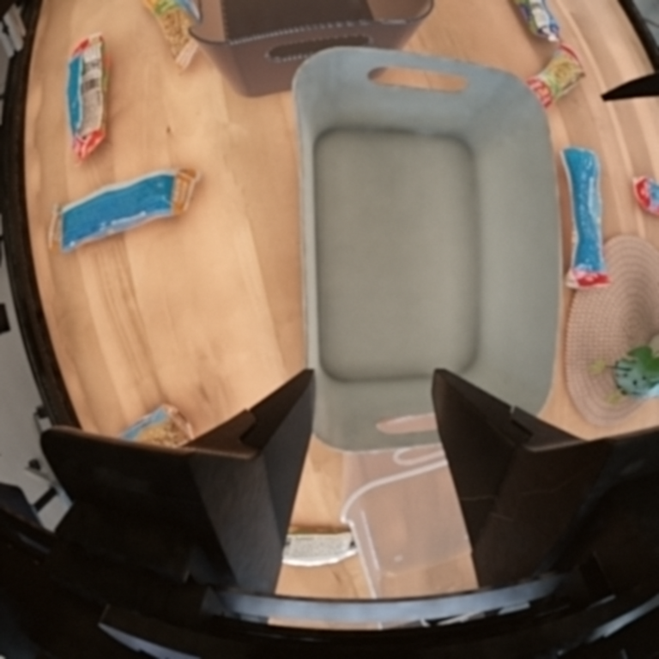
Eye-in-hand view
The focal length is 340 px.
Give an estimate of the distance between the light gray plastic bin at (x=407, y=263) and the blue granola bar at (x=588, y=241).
15.0 cm
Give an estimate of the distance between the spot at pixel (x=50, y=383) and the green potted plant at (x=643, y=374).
47.4 cm
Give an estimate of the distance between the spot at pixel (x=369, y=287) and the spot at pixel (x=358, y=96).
12.4 cm
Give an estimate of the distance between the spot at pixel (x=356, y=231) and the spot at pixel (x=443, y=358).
10.9 cm
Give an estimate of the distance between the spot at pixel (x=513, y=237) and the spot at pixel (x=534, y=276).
3.0 cm
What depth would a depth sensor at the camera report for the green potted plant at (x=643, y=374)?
18.8 cm
